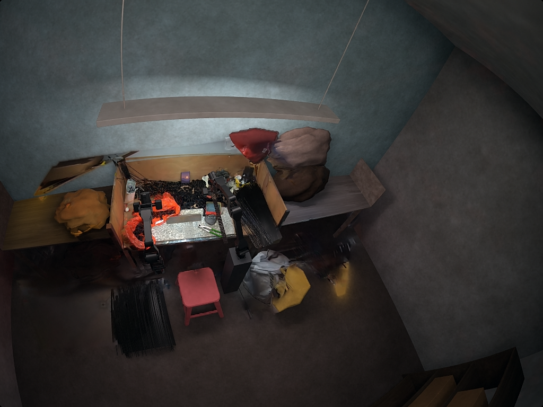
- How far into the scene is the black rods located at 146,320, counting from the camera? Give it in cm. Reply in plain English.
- The black rods located at 146,320 sits about 165 cm away.
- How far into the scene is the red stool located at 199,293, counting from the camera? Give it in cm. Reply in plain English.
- The red stool located at 199,293 sits about 167 cm away.
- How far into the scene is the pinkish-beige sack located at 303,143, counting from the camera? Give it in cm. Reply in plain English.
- The pinkish-beige sack located at 303,143 sits about 177 cm away.
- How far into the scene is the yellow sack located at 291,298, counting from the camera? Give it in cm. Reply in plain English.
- The yellow sack located at 291,298 sits about 196 cm away.
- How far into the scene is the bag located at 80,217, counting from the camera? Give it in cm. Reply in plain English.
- The bag located at 80,217 sits about 131 cm away.
